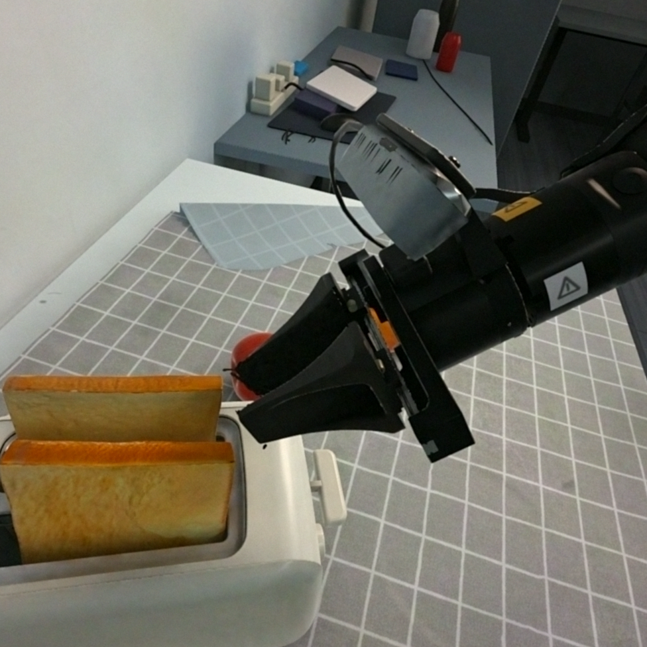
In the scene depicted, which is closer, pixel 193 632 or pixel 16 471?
pixel 16 471

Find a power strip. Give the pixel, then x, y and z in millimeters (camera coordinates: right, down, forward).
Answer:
(274, 97), at (-122, -557, 1184)

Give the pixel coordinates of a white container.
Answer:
[428,28]

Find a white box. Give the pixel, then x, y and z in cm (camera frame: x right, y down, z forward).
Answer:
(344, 85), at (5.5, -63.0, 127.7)

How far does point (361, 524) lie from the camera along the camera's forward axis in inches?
17.71

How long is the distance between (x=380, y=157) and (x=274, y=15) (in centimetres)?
126.0

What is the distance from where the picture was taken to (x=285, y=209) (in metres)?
0.80

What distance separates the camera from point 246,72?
111.9 cm

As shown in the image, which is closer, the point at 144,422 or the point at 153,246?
the point at 144,422

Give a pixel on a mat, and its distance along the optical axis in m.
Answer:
(307, 126), 1.156 m

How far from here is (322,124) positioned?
3.777 ft

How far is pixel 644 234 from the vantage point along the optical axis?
0.655 ft

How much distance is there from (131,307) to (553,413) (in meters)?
0.55

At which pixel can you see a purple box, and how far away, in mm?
(315, 103), 1187 mm

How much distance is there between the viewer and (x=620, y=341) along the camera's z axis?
2.305 ft

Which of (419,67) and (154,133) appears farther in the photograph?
(419,67)

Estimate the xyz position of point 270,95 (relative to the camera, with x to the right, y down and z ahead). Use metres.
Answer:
(-0.128, -0.547, 1.154)

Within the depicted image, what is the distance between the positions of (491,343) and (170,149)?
800 mm

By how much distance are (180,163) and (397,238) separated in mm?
863

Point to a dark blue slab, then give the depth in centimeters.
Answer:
(410,71), 158.4 centimeters

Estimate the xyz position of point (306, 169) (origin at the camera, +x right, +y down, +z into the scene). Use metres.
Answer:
(-0.037, -0.335, 1.043)

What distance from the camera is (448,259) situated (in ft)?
0.69

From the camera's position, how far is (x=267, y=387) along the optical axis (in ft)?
0.86
